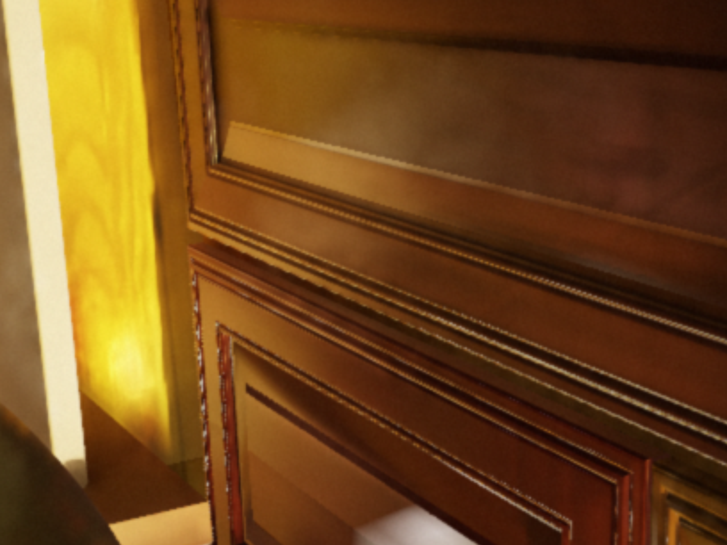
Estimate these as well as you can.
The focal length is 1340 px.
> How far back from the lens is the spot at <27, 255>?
35.8 cm
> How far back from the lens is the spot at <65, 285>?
36.1 cm
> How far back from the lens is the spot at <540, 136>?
69.8 cm
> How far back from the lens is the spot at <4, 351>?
40.2 cm
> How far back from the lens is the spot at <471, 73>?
74.4 cm
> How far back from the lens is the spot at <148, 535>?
35.8 cm
